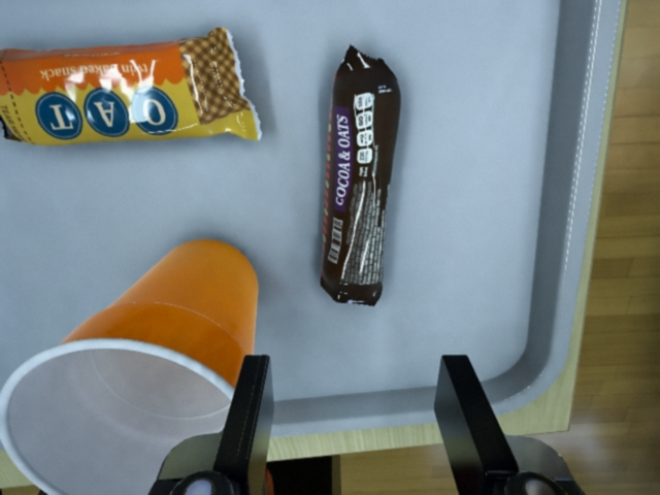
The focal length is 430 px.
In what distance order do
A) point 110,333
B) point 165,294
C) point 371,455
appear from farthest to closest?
point 371,455 → point 165,294 → point 110,333

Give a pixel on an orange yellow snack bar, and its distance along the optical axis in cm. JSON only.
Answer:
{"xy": [173, 78], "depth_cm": 18.9}

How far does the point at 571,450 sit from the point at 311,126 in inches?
61.87

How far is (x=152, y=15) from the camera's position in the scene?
0.658 ft

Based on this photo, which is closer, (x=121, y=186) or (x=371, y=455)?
(x=121, y=186)

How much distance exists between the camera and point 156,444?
19.9 centimetres

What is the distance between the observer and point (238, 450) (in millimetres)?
89

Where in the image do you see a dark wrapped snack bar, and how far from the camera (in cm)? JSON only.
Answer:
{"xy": [374, 124], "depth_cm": 19.5}

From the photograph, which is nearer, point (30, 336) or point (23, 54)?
point (23, 54)

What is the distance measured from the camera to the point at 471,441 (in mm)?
93

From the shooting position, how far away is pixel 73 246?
25.2 centimetres

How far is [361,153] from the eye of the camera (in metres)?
0.20

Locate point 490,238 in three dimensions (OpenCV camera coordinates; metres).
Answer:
(0.094, -0.005, 0.251)

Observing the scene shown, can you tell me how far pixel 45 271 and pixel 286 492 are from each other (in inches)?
32.90

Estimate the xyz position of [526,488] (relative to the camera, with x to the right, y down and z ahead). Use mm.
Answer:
(36, 44, 78)

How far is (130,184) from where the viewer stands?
23.6cm

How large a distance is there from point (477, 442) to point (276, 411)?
0.759 feet

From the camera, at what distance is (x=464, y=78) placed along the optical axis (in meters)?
0.21

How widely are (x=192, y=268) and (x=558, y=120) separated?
7.78 inches
